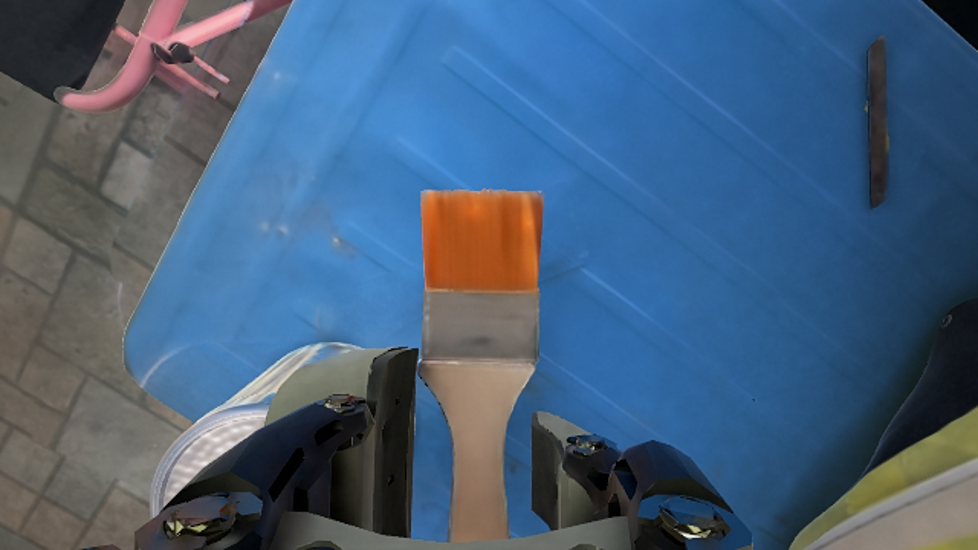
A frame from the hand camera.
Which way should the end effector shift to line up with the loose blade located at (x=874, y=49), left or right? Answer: Right for the loose blade located at (x=874, y=49).
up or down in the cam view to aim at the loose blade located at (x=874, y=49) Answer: Up, toward the loose blade located at (x=874, y=49).
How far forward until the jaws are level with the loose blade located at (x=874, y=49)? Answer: Around 2.2 inches forward.
